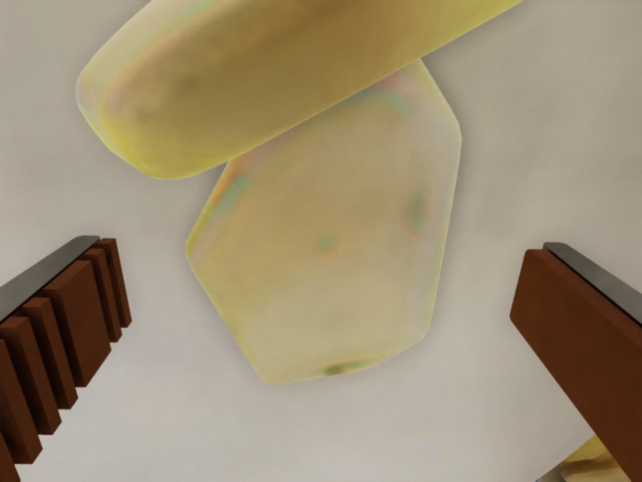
Looking at the point at (338,455) and the point at (632,152), what sits nearer the lens is the point at (632,152).
The depth offset of the point at (227,398) relative to the point at (34,232) is 2 centimeters.
In this image, the depth of the point at (536,103) is roughly 8 centimeters.
The point at (469,34) sits 8 centimeters from the camera.
The range from the camera to the point at (620,211) is 9 centimeters.
